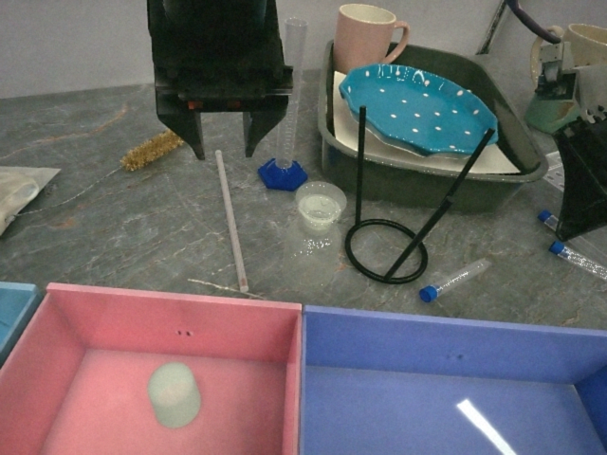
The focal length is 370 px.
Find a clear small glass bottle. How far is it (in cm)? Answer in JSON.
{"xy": [315, 255], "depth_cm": 28.6}
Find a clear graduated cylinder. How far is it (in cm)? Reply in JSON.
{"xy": [284, 166], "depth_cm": 41.1}
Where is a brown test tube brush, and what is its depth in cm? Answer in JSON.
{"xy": [139, 152], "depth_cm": 40.9}
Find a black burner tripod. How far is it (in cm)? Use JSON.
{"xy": [423, 232], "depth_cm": 26.2}
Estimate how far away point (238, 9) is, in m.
0.184
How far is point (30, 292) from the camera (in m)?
0.211
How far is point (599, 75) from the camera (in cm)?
35.5
